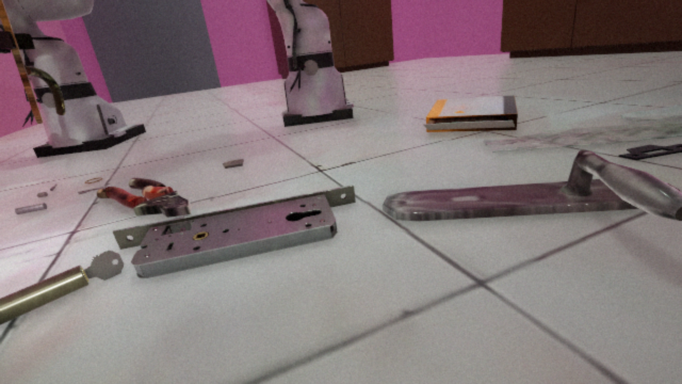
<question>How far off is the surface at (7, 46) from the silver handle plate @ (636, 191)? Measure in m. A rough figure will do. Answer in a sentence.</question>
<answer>The vector from the silver handle plate @ (636, 191) to the surface at (7, 46) has a length of 0.73 m.</answer>
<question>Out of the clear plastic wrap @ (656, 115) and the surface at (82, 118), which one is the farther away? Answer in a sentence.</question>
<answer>Between the surface at (82, 118) and the clear plastic wrap @ (656, 115), the one that lies farther from the camera is the surface at (82, 118).</answer>
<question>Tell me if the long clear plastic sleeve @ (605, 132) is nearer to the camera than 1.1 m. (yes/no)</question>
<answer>yes</answer>
